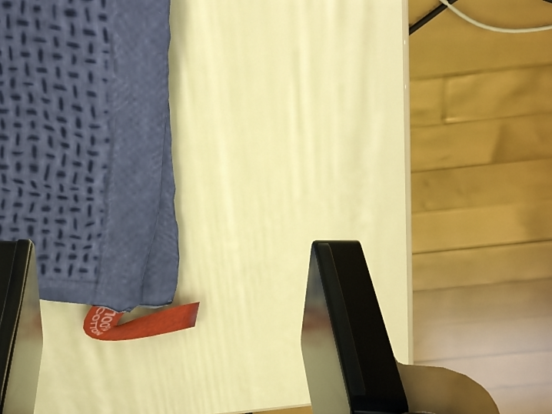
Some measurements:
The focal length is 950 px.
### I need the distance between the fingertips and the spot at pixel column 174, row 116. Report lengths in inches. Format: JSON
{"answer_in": 4.9}

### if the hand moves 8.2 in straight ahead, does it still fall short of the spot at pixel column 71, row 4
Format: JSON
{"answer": false}

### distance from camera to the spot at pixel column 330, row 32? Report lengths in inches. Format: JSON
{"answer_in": 10.0}

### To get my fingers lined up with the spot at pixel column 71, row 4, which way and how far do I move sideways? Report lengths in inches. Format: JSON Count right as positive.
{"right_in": -0.9}

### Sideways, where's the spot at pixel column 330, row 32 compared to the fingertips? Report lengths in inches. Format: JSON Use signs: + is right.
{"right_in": 1.7}

